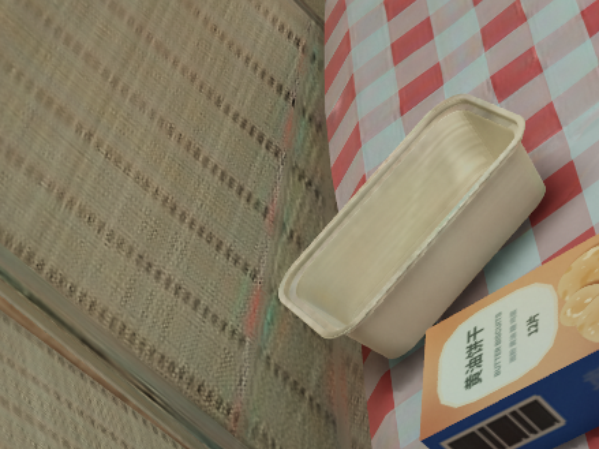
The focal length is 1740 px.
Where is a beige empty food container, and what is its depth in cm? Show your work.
Pixel: (489, 175)
Endpoints: (324, 338), (519, 115)
Size in the image = sqrt((519 - 324)**2 + (338 - 115)**2) = 296 px
Actual size ~ 18.3 cm
Depth = focal length * actual size / size in the image = 1740 * 18.3 / 296 = 107.6 cm
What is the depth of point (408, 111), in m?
1.31
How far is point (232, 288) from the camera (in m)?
1.40
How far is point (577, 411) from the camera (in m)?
0.91
